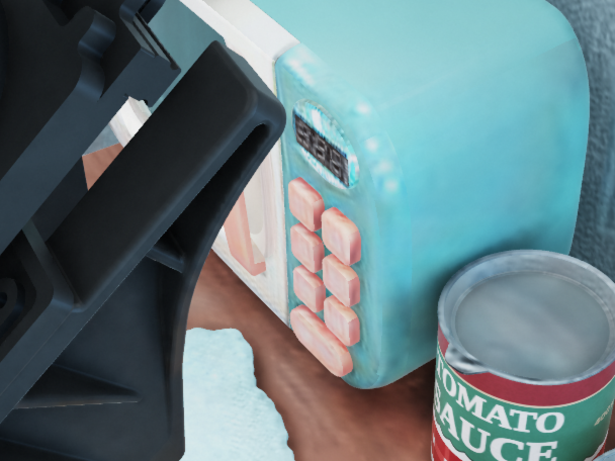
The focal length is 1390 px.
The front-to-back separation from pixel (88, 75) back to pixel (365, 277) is 272 mm.
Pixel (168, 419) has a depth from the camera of 315 mm.
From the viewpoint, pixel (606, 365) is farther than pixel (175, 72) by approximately 234 mm.
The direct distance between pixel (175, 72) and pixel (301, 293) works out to 314 mm.
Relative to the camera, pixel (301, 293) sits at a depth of 552 mm.
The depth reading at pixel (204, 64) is 253 mm.
